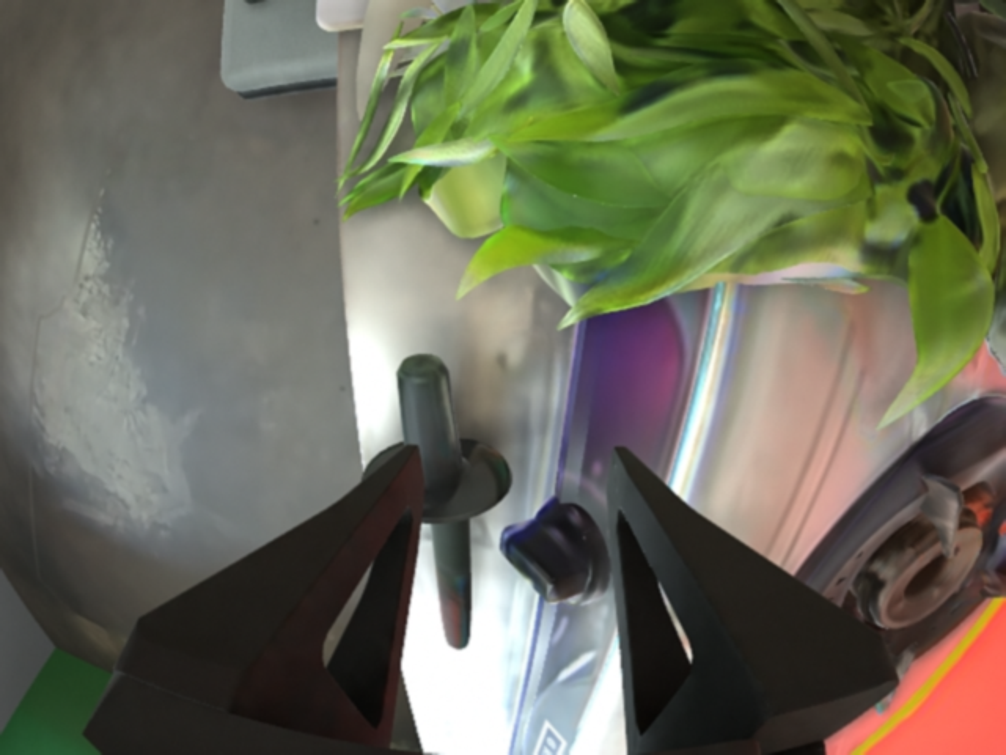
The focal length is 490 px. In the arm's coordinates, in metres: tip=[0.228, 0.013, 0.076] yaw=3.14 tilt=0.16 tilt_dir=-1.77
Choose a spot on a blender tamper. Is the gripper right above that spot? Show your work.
Blender tamper: at (451, 488)
Where the gripper would land: (512, 307)
Gap right in the picture ≈ -0.030 m
Gap up in the picture ≈ -0.080 m
Picture right, in the arm's axes = (cos(yaw), sin(yaw)) = (cos(3.14), sin(3.14)) = (-1.000, 0.002)
Picture up, in the arm's axes = (-sin(yaw), cos(yaw)) = (-0.002, -1.000)
Move = gap right * picture right + gap up * picture up = -0.030 * (-1.000, 0.002) + (-0.080) * (-0.002, -1.000) = (0.030, 0.080) m
Target = tip + move = (0.228, 0.013) + (0.030, 0.080) = (0.258, 0.093) m
Length of the move = sqrt(0.030^2 + 0.080^2) = 0.085 m
Lined up (within 0.02 m)? 0.085 >= 0.02, so no
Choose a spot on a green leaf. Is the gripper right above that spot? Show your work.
Green leaf: at (708, 224)
Where the gripper would land: (512, 307)
Gap right in the picture ≈ 0.048 m
Gap up in the picture ≈ 0.055 m
Picture right, in the arm's axes = (cos(yaw), sin(yaw)) = (cos(3.14), sin(3.14)) = (-1.000, 0.002)
Picture up, in the arm's axes = (-sin(yaw), cos(yaw)) = (-0.002, -1.000)
Move = gap right * picture right + gap up * picture up = 0.048 * (-1.000, 0.002) + 0.055 * (-0.002, -1.000) = (-0.048, -0.055) m
Target = tip + move = (0.228, 0.013) + (-0.048, -0.055) = (0.180, -0.042) m
Length of the move = sqrt((-0.048)^2 + (-0.055)^2) = 0.073 m
Lined up (within 0.02 m)? 0.073 >= 0.02, so no
